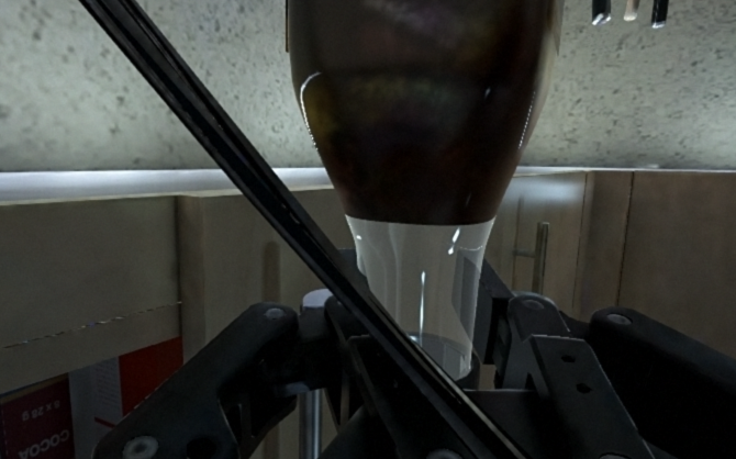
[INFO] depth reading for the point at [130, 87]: 47 cm.
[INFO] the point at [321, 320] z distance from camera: 13 cm.
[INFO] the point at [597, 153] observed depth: 124 cm.
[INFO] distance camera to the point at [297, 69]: 13 cm.
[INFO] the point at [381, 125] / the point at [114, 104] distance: 43 cm.
